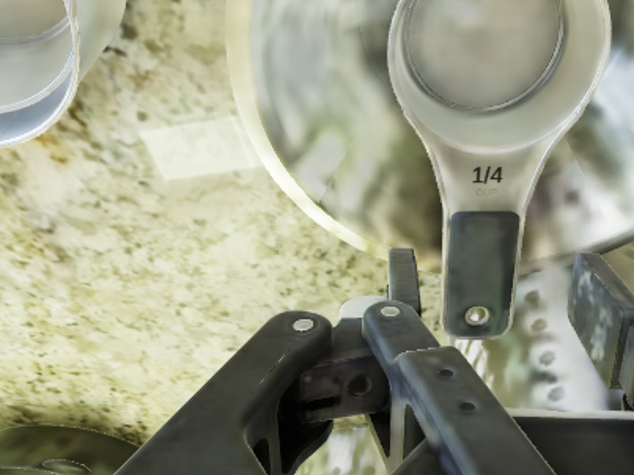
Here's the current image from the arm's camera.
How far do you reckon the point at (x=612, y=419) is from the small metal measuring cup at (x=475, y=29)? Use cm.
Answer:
12.3 cm.
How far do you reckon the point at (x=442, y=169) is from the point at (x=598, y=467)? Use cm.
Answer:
10.0 cm.
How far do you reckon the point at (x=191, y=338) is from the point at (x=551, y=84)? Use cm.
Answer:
22.1 cm.
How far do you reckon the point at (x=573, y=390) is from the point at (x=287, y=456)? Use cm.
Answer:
9.9 cm.
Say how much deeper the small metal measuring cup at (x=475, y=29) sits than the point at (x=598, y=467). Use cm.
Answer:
8.9 cm.
